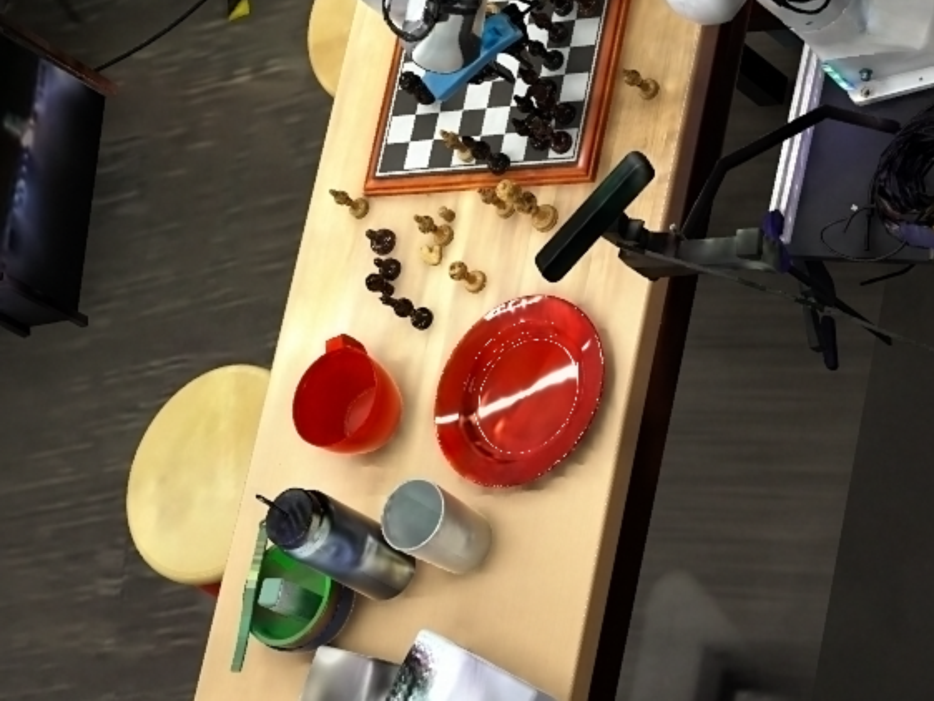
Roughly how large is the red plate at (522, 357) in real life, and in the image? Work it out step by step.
Physical size ≈ 25.7 cm
Edge pixels: (473, 483), (565, 300)
Apparent size = √((565 - 473)² + (483 - 300)²) = 205 px
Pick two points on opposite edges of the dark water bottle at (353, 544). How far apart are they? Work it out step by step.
Physical size ≈ 8.9 cm
Edge pixels: (335, 581), (368, 516)
Apparent size = √((368 - 335)² + (581 - 516)²) = 73 px
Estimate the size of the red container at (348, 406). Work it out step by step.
Physical size ≈ 14.5 cm
Edge pixels: (304, 372), (393, 434)
Apparent size = √((393 - 304)² + (434 - 372)²) = 108 px
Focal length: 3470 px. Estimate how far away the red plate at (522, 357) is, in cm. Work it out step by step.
Distance = focal length × physical size / apparent size = 3470 × 25.7 / 205 = 435.0 cm
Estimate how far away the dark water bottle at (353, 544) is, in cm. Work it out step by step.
Distance = focal length × physical size / apparent size = 3470 × 8.9 / 73 = 423.1 cm
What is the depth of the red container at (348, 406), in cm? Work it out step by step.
Distance = focal length × physical size / apparent size = 3470 × 14.5 / 108 = 465.9 cm
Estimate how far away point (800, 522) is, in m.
5.29
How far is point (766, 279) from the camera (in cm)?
551.0
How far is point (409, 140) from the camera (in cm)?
465.6
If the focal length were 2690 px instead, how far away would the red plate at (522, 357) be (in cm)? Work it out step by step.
Distance = focal length × physical size / apparent size = 2690 × 25.7 / 205 = 337.2 cm
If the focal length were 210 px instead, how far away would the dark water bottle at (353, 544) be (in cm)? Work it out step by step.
Distance = focal length × physical size / apparent size = 210 × 8.9 / 73 = 25.6 cm
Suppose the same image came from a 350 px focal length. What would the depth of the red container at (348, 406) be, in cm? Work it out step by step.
Distance = focal length × physical size / apparent size = 350 × 14.5 / 108 = 47.0 cm
